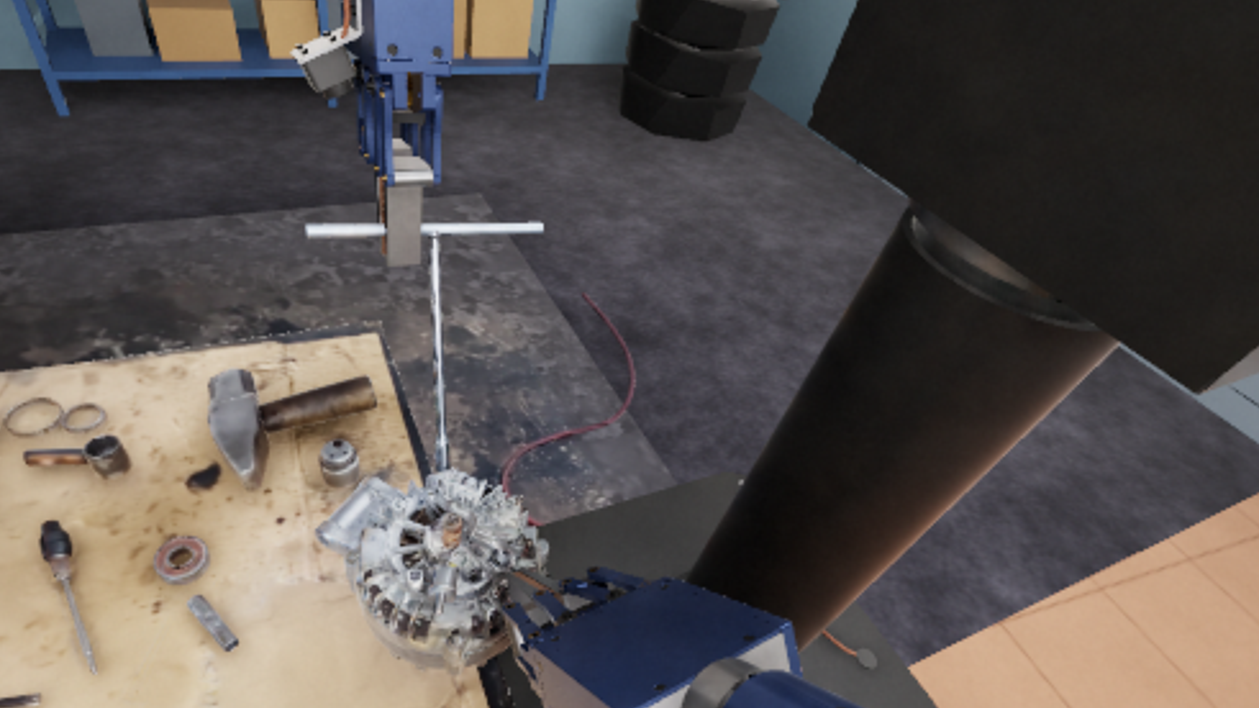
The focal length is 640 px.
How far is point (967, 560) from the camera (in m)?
1.52
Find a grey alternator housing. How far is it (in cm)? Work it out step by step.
Pixel: (442, 557)
Edge pixels: (361, 608), (527, 511)
Apparent span = √((527 − 361)² + (608 − 511)²) = 192 px
Real span ≈ 12.8 cm
Depth = focal length × real span ÷ apparent span = 640 × 12.8 ÷ 192 = 42.7 cm
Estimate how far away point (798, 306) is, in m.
2.15
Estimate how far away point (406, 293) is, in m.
1.89
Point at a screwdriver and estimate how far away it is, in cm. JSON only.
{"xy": [57, 539], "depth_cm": 50.7}
